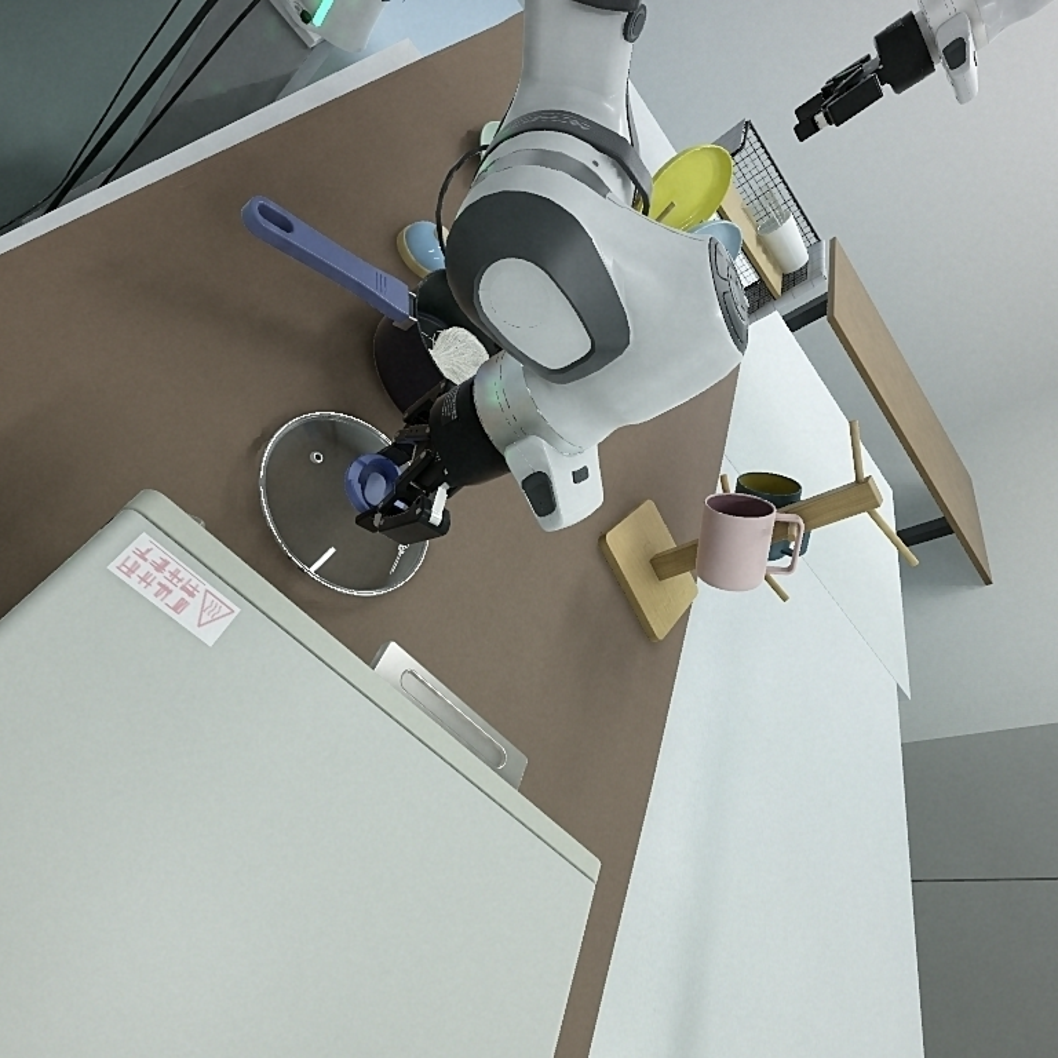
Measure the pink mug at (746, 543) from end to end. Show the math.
Physical span ≈ 11.9 cm
Edge pixels: (698, 537), (800, 550)
Span in the image = sqrt((800 - 698)^2 + (550 - 537)^2) = 103 px
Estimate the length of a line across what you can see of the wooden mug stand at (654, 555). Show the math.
Physical span ≈ 16.3 cm
Edge pixels: (630, 509), (684, 610)
Span in the image = sqrt((684 - 630)^2 + (610 - 509)^2) = 115 px
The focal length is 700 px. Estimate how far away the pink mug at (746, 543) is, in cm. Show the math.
Distance from the camera = focal length * physical span / span in the image = 700 * 11.9 / 103 = 80.9 cm
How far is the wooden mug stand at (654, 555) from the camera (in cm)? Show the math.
Distance from the camera = focal length * physical span / span in the image = 700 * 16.3 / 115 = 99.2 cm
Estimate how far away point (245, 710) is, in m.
0.325
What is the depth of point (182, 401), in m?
0.562
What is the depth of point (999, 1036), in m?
1.633
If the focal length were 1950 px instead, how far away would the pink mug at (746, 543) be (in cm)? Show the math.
Distance from the camera = focal length * physical span / span in the image = 1950 * 11.9 / 103 = 225.3 cm
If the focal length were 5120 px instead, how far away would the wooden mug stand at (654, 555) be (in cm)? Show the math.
Distance from the camera = focal length * physical span / span in the image = 5120 * 16.3 / 115 = 725.7 cm
